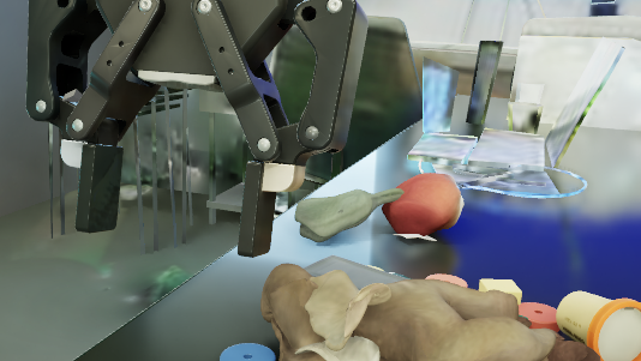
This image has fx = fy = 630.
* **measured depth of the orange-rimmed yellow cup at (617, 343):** 433 mm.
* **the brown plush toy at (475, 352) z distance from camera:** 362 mm.
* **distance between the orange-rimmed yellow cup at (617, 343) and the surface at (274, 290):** 239 mm.
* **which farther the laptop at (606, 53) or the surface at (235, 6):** The laptop at (606, 53).
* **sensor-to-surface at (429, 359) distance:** 352 mm.
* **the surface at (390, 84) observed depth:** 1711 mm.
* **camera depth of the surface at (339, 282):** 404 mm.
